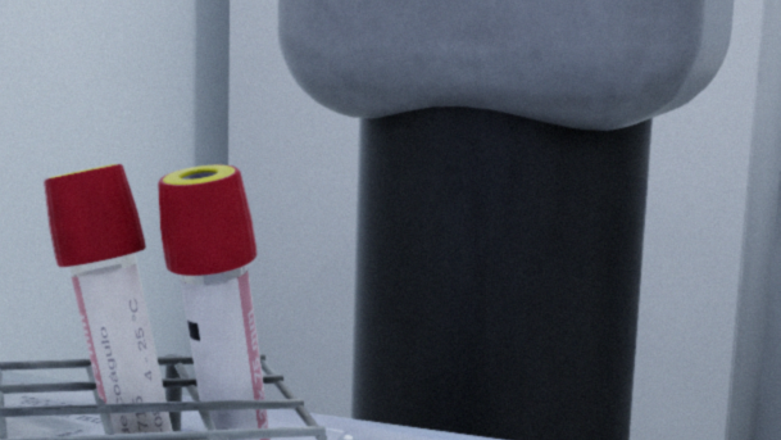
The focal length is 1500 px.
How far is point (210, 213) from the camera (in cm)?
26.0
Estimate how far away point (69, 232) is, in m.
0.268
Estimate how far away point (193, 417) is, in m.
0.385
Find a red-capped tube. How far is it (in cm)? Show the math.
Pixel: (105, 231)
Edge pixels: (83, 170), (102, 260)
Apparent size = sqrt((102 - 83)^2 + (260 - 170)^2) = 92 px
Real size ≈ 1.6 cm
Depth = focal length * real size / apparent size = 1500 * 1.6 / 92 = 26.1 cm
